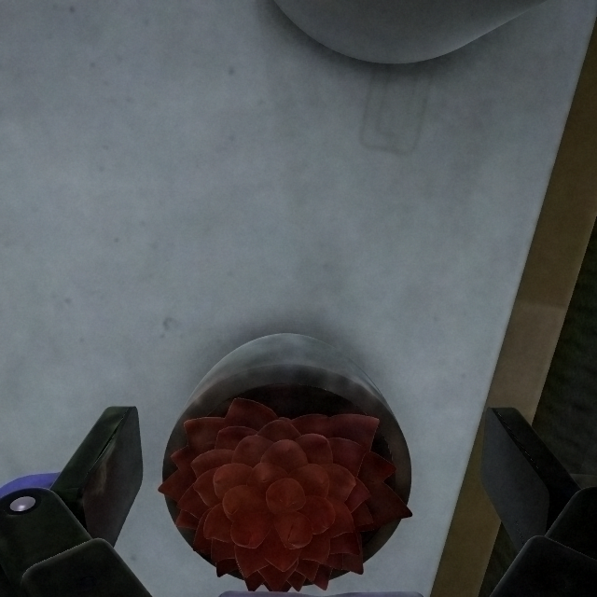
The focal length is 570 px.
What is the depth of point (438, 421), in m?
0.193
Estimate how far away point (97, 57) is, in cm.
16.3
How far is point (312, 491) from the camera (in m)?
0.126
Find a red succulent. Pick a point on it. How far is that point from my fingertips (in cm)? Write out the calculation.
Where the fingertips would meet: pixel (309, 413), depth: about 15.6 cm
Red succulent: pixel (285, 477), depth: about 12.5 cm
Forward = object depth - fingertip depth = 12.5 - 15.6 = -3.1 cm
Right of the fingertips: about -0.6 cm
Down from the fingertips: about 0.8 cm
Straight-line distance = sqrt(forward^2 + right^2 + down^2) = sqrt((-3.1)^2 + (-0.6)^2 + 0.8^2) = 3.3 cm
